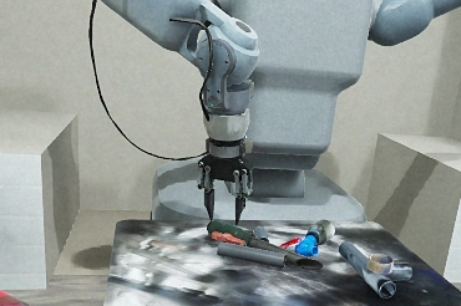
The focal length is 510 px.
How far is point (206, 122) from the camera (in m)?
0.816
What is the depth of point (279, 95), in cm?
108.7
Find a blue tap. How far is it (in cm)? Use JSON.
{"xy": [322, 236], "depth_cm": 101.8}
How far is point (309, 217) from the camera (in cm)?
125.7
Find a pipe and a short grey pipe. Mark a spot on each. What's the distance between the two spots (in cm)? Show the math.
Pipe: at (233, 234), depth ≈ 97.4 cm
Short grey pipe: at (266, 254), depth ≈ 91.2 cm
Difference across the image ≈ 7.2 cm
Depth difference = 97.4 − 91.2 = 6.2 cm
Distance = √(difference across the image² + depth difference²) = √(7.2² + 6.2²) = 9.5 cm
